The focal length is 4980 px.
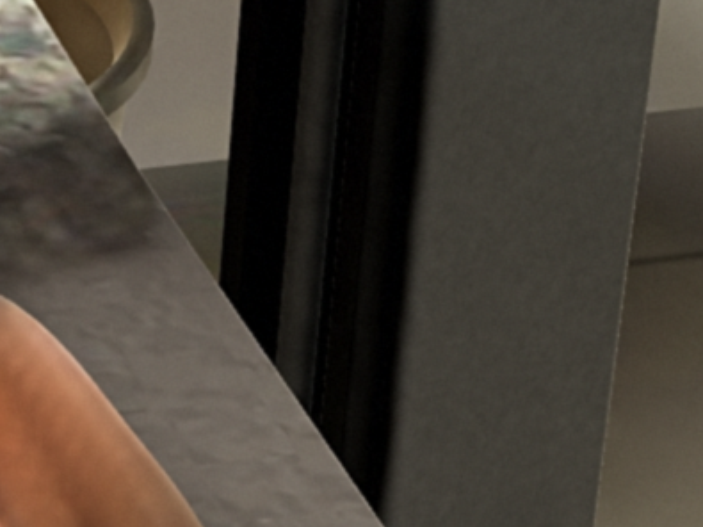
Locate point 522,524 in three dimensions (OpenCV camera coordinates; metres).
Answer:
(0.061, 0.094, 1.790)

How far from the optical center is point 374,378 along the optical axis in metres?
1.73

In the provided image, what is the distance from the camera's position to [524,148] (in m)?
1.70

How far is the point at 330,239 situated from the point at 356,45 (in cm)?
9.6

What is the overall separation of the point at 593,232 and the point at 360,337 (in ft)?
0.31

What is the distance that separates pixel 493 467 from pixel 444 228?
0.11m

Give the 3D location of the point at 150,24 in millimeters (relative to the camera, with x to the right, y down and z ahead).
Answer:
(-94, -111, 2317)

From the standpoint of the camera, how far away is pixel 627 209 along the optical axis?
5.730ft

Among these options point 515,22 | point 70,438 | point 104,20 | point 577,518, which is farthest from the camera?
point 104,20

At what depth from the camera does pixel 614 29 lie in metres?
1.70

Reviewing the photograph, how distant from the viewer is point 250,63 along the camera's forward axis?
5.666ft

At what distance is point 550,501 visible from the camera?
179.3 cm

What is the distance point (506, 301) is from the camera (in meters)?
1.73

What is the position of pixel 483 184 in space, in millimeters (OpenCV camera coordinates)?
(45, -27, 1699)

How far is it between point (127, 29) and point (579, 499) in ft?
1.91

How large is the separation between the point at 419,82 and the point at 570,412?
16.7cm

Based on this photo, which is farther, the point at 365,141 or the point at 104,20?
the point at 104,20

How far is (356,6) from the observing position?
5.545 feet

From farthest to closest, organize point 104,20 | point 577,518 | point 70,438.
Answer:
point 104,20 → point 577,518 → point 70,438

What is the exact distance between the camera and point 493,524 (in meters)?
1.78

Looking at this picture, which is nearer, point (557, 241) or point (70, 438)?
point (70, 438)

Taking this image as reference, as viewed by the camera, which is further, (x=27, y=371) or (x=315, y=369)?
(x=315, y=369)

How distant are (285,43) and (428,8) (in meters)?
0.09
